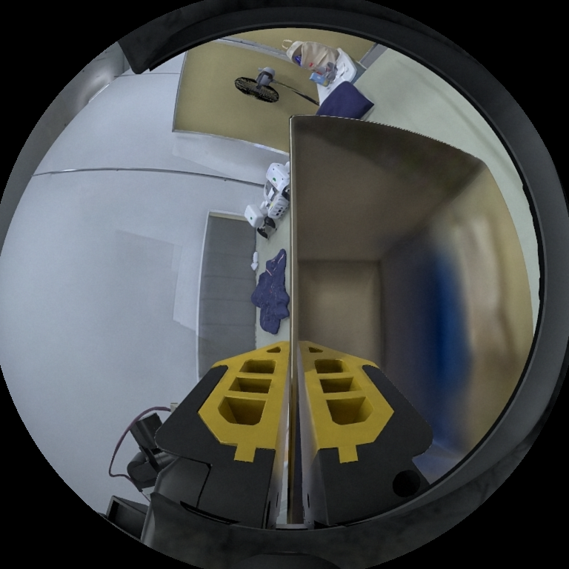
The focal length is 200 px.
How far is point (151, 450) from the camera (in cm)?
24.3
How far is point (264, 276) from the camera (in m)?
1.095
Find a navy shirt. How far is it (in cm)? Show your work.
Location: (264, 294)
Edges: (267, 260), (272, 334)
Size in pixels = √((272 − 267)² + (334 − 260)²) = 74 px
Real size ≈ 38.5 cm
Distance from the camera = focal length × real size ÷ size in pixels = 200 × 38.5 ÷ 74 = 104.1 cm
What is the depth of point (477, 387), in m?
0.092
